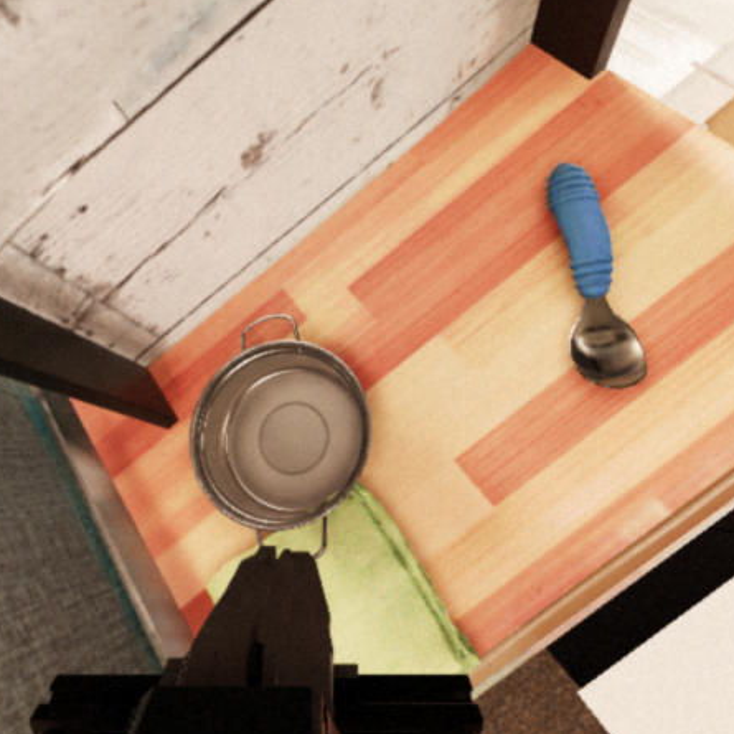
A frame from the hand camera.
Would you say the spoon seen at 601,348 is less than 10 centimetres from the gripper's fingertips? True or false? false
what sideways move puts the gripper in line with point 487,88? Use cm. 12.0 centimetres right
How far ahead along the tool axis is the silver metal pot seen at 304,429 from the TCP? Use cm. about 11.1 centimetres
To center the gripper on point 607,637, go left or right? right
image from the wrist: is it up or down to get on point 607,637 down
